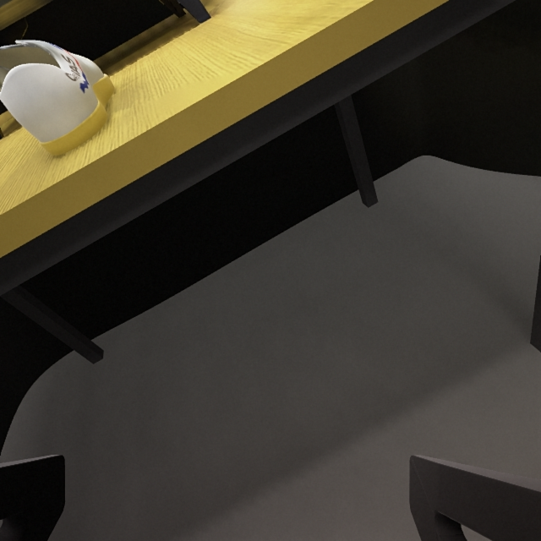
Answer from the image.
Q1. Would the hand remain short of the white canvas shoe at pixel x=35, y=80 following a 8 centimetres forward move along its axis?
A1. yes

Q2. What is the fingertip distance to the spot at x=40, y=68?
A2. 31.1 centimetres

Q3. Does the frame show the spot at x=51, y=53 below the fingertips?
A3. no

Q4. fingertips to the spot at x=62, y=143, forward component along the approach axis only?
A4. 20.3 centimetres

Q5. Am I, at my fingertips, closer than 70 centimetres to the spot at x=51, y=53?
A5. yes

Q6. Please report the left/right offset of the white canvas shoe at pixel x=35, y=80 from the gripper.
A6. left by 16.2 centimetres

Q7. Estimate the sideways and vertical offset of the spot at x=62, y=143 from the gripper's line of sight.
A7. left by 15.9 centimetres, up by 15.5 centimetres

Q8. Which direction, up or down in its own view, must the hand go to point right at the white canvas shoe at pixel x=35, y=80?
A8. up

